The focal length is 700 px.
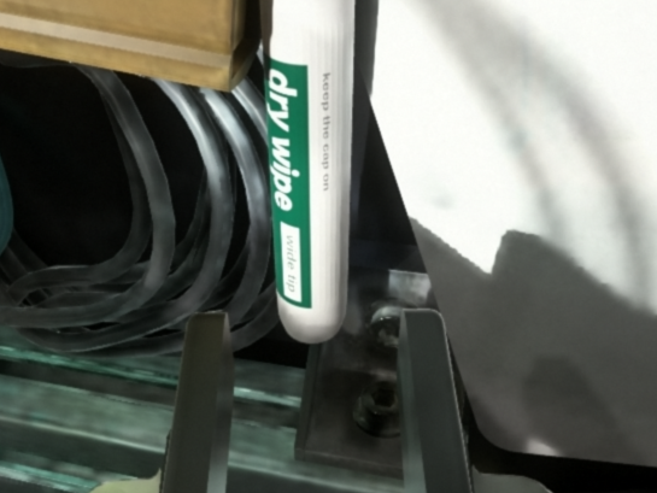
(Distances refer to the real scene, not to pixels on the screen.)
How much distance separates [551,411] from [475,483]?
0.247ft

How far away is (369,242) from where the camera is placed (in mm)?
195

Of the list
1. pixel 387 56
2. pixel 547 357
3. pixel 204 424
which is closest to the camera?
pixel 204 424

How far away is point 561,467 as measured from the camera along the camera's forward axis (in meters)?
0.22

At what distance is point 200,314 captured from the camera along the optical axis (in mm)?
114

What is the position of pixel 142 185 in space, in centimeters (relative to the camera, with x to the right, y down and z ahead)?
(-4.8, -1.6, 18.0)

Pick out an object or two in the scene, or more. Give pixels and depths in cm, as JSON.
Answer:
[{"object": "green marker", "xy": [309, 283], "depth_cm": 15.8}, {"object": "grey cable coil", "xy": [106, 294], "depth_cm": 20.4}]

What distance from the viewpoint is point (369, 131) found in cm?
18.1

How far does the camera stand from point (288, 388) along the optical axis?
8.03 inches

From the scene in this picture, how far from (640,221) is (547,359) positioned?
41mm

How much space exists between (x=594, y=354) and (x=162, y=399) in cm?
12.7

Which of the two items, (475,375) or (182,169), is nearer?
(475,375)

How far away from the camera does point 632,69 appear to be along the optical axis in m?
0.12

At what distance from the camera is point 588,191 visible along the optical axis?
132 mm

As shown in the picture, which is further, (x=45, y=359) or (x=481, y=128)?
(x=45, y=359)

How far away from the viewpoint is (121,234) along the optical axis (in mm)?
218

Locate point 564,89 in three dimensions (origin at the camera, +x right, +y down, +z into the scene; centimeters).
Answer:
(4.2, -2.8, 12.4)

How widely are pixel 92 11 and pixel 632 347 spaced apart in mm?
123
